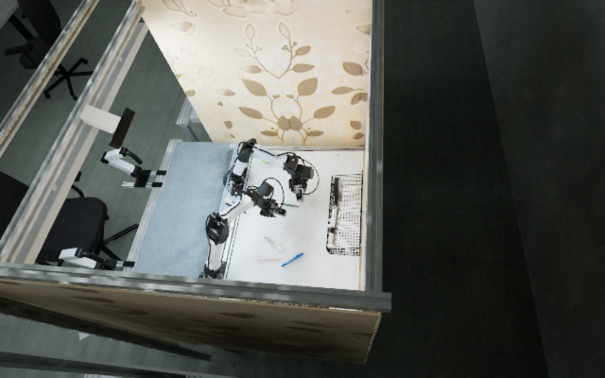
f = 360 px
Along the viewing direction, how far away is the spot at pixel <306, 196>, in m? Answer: 2.11 m
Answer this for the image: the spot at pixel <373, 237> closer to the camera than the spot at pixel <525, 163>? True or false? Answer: true
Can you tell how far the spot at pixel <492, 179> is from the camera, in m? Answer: 2.85 m
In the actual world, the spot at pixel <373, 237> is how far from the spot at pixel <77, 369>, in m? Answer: 1.29 m
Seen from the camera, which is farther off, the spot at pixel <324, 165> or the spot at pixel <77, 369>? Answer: the spot at pixel <324, 165>
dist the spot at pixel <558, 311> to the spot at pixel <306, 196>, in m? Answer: 1.61 m
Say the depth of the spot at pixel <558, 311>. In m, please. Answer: 2.08 m
